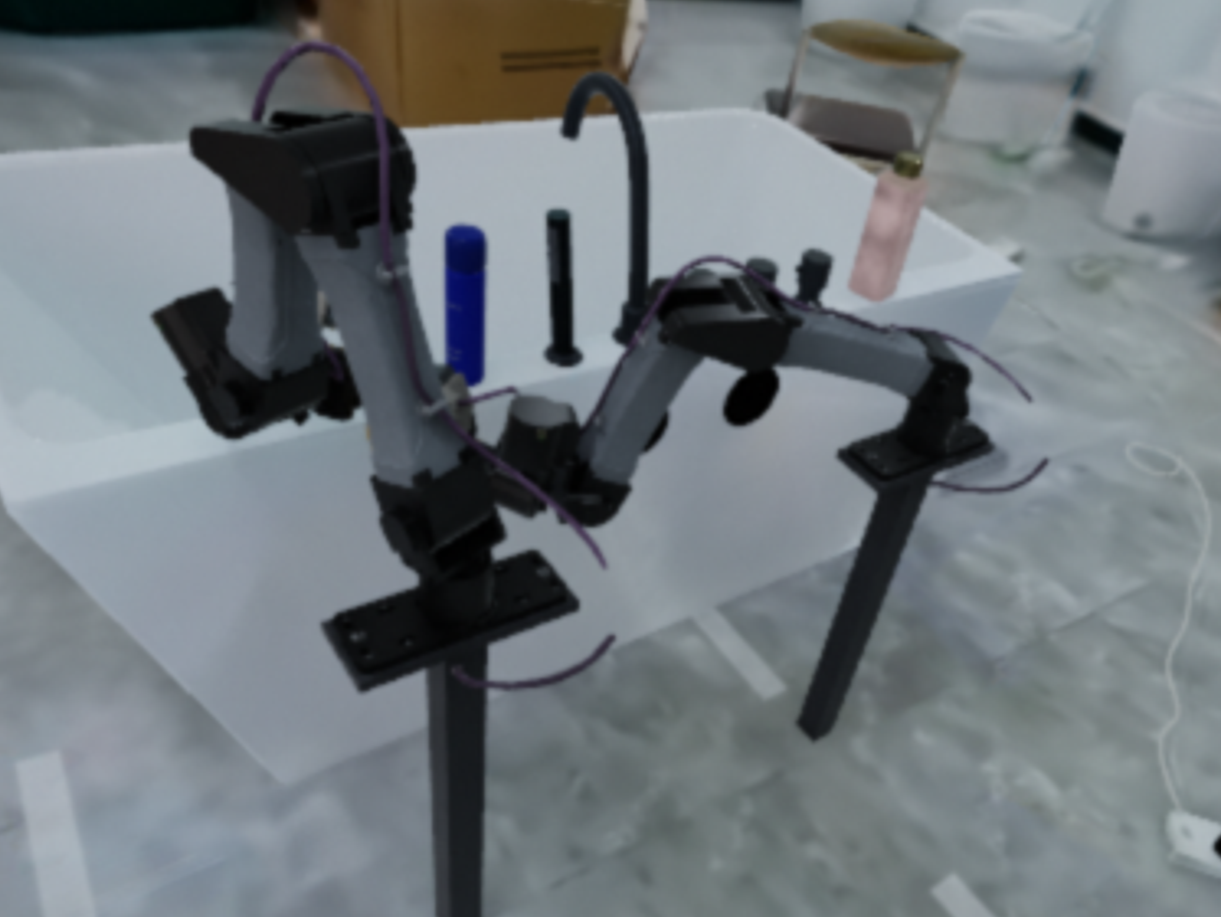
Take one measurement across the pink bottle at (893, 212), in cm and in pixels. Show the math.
Real span ≈ 21.5 cm
Opposite edges: (867, 297), (912, 151)
Span in pixels = √((912 - 867)² + (297 - 151)²) = 153 px
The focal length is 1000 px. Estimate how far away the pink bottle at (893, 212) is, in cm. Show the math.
Distance = focal length × real span / span in pixels = 1000 × 21.5 / 153 = 140.5 cm
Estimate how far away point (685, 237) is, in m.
2.085
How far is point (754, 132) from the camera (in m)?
2.063
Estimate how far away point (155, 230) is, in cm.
147.6
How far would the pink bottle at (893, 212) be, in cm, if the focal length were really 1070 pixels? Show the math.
Distance = focal length × real span / span in pixels = 1070 × 21.5 / 153 = 150.4 cm
